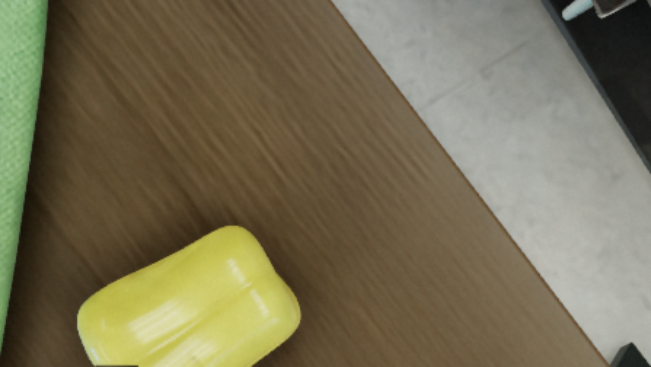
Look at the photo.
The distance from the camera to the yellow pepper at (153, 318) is 31.5 cm.
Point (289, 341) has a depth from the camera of 35.6 cm.
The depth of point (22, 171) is 34.7 cm.
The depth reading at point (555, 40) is 104.1 cm.
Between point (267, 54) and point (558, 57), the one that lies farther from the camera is point (558, 57).
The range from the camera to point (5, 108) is 34.5 cm.
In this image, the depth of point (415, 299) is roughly 35.4 cm.
